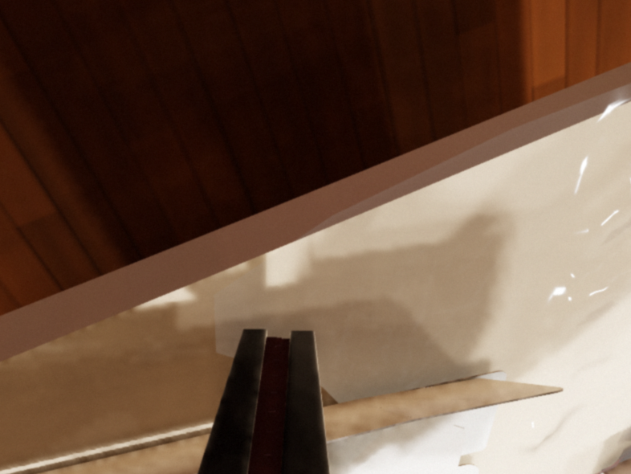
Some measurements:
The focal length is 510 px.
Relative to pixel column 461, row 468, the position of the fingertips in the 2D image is higher.
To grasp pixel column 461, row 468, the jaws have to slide right.
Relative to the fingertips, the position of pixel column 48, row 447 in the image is lower.
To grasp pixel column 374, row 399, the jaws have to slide right.
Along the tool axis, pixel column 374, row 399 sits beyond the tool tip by 3.1 centimetres.
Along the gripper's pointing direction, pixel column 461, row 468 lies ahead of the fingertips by 5.1 centimetres.
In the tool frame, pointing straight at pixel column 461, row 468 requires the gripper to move down.
